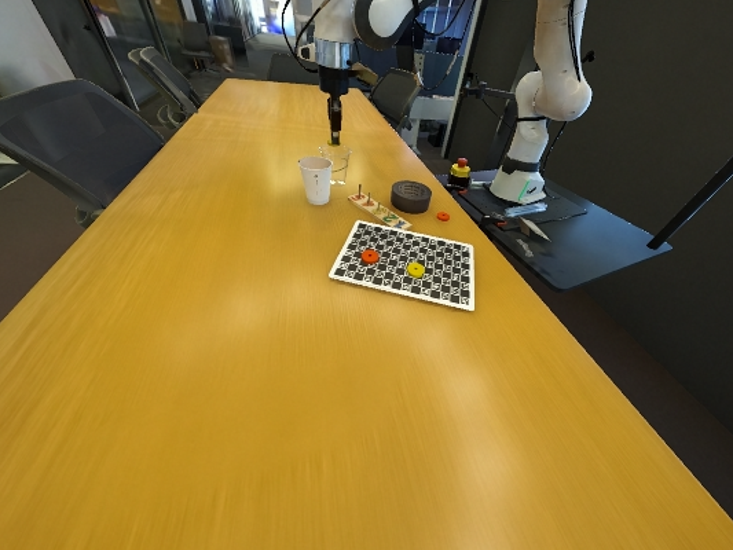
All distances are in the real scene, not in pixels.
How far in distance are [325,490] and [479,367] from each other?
0.881ft

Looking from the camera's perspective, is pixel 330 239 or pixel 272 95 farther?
pixel 272 95

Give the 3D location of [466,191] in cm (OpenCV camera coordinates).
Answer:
(42.9, -34.8, 100.8)

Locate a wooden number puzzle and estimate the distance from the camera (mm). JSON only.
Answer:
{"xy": [399, 224], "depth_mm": 680}

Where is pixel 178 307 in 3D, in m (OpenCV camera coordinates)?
(-0.309, 0.050, 0.493)

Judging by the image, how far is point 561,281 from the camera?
670 mm

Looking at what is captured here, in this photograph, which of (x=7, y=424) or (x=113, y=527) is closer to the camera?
(x=113, y=527)

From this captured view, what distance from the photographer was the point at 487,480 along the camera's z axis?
32.2cm

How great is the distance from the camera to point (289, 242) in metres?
0.626

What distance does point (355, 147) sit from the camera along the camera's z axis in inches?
42.65

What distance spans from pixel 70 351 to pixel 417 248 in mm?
592

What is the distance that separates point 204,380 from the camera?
16.06 inches

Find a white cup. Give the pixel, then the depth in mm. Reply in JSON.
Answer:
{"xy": [311, 172], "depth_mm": 668}

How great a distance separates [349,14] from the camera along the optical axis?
537 millimetres

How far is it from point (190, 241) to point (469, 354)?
61.7cm

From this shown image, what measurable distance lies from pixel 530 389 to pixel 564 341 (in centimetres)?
14.0

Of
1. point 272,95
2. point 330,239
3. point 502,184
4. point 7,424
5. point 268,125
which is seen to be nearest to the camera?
point 7,424

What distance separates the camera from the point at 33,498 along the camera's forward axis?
0.326 meters

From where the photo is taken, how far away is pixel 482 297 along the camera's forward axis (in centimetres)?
52.6

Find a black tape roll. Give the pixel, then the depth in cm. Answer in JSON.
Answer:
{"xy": [407, 190], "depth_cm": 78.9}
